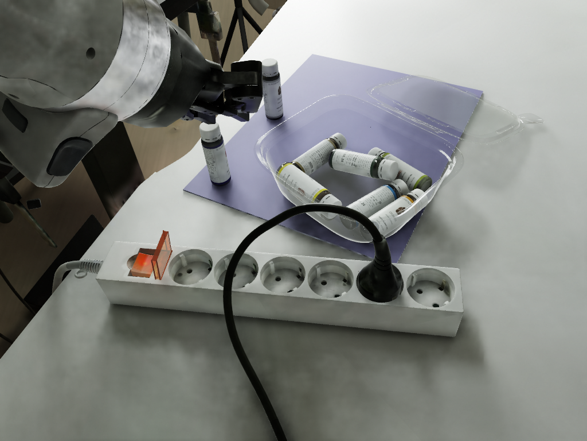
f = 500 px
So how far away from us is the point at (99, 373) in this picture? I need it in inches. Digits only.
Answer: 16.8
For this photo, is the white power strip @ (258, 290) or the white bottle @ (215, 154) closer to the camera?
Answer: white power strip
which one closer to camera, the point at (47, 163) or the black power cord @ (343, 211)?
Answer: point at (47, 163)
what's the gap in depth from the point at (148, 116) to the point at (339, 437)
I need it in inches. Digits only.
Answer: 2.2
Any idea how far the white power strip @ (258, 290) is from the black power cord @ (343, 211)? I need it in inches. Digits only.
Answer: 4.1
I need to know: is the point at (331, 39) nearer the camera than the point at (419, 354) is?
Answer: no
